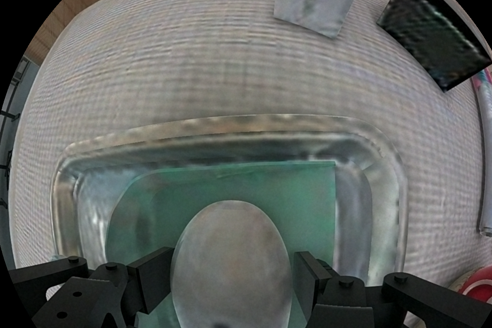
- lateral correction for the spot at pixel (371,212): right: 83 millimeters
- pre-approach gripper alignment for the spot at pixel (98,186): left: 105 millimeters / up: 43 millimeters
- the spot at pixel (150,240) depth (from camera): 95 millimeters
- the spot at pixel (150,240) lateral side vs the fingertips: left
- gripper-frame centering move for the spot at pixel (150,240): left: 53 millimeters / up: 11 millimeters
